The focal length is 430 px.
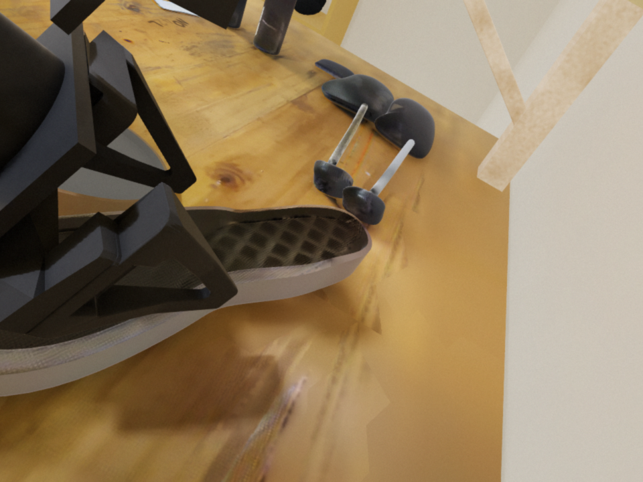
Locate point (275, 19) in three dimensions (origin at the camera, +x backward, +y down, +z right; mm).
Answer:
(-583, -299, -62)

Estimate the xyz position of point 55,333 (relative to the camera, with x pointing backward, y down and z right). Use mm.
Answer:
(-152, 32, -92)

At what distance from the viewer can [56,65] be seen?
0.152 metres

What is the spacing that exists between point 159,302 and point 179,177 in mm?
103

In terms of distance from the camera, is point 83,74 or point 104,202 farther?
point 104,202

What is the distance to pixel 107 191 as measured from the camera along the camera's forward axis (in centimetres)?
27.9

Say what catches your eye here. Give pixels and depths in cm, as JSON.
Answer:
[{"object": "dark bottle", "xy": [272, 10], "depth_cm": 57.7}, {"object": "black shoe tree", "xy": [401, 130], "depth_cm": 55.7}]

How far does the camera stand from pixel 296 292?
0.289m

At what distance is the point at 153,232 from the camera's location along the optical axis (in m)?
0.137

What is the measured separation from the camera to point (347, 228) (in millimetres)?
338

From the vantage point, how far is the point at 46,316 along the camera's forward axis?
144mm

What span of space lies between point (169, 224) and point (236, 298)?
5.23 inches

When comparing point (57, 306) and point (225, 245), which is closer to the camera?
point (57, 306)

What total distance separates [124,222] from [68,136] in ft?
0.104

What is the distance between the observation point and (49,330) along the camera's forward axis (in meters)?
0.148

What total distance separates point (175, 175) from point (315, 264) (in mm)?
102

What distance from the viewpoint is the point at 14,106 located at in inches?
5.40

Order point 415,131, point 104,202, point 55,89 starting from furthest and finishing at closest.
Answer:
point 415,131 > point 104,202 > point 55,89
